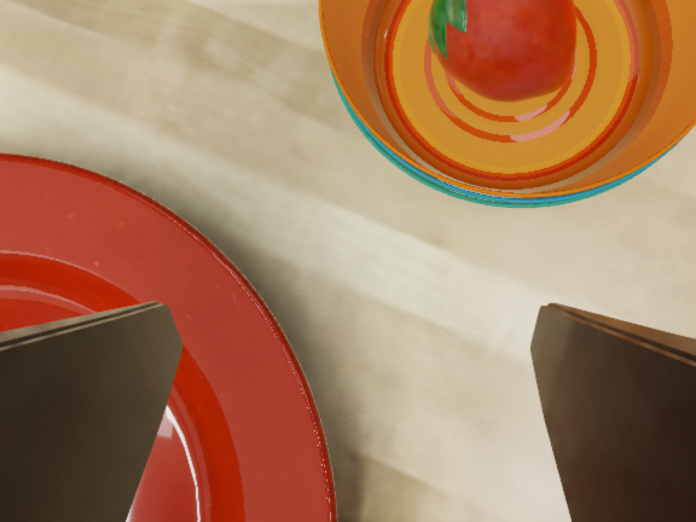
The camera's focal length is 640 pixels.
Please report the distance between the lens and the point at (551, 328). Use cm. No need to be exact. Tell me briefly. Answer: Maybe 10 centimeters.
Not the pixel distance, the real one: how far is the point at (338, 365) from the point at (191, 219)? Use cm. No need to be exact. Tell me briefly. Answer: I get 8 centimeters.
Next, the distance between the point at (373, 423) and the point at (419, 202). Use cm. No need to be exact. Tell me briefly. Answer: Roughly 8 centimeters in a straight line.
Is the camera more than 30 centimeters away from the point at (338, 365)? (yes/no) Answer: no
Give the depth of the point at (191, 219) relative to the camera. Use cm. No need to be exact. Tell me briefly. Answer: Somewhere near 25 centimeters.
